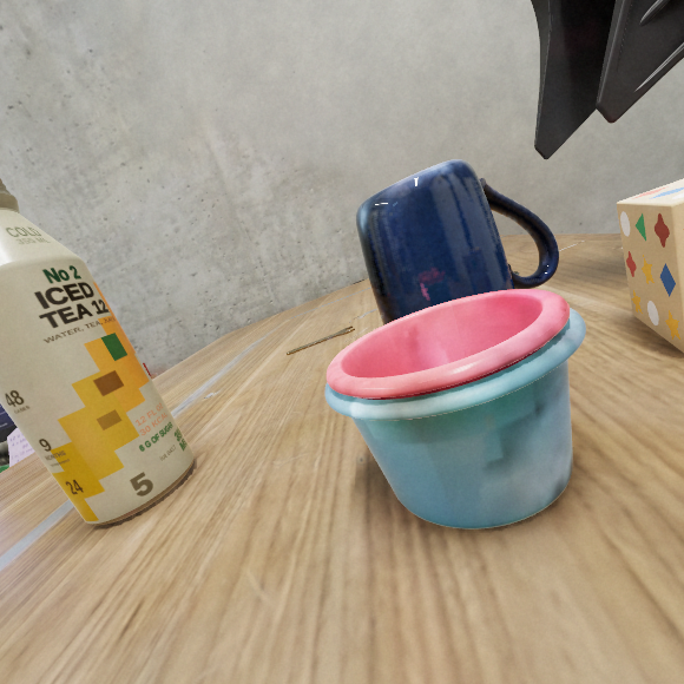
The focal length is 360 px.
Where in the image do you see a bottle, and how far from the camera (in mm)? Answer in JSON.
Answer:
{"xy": [77, 340], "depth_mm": 166}

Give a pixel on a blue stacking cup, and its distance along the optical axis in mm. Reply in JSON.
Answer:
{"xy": [431, 449], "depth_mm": 88}

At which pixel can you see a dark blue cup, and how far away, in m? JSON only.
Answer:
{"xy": [414, 221], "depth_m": 0.194}

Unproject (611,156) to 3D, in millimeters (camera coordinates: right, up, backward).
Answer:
(585, 398, -843)

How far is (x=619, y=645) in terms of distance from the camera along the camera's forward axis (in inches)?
2.49

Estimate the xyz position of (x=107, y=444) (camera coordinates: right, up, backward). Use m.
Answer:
(-0.118, -0.052, -0.169)

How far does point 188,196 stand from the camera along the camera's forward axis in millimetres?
970

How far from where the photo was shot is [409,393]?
81 mm

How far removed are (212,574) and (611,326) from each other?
0.214 meters

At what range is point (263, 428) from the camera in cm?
22.8

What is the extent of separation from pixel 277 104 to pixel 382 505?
1001 millimetres

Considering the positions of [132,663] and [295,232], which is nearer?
[132,663]

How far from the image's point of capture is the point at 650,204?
0.142 metres

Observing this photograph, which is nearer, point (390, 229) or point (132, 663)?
point (132, 663)

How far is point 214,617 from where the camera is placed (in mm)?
99

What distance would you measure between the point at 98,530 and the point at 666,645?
0.226 meters

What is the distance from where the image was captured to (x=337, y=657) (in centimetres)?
7.7

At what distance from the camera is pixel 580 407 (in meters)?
0.134

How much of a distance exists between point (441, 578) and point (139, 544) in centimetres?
13.7

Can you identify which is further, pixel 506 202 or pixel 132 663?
pixel 506 202
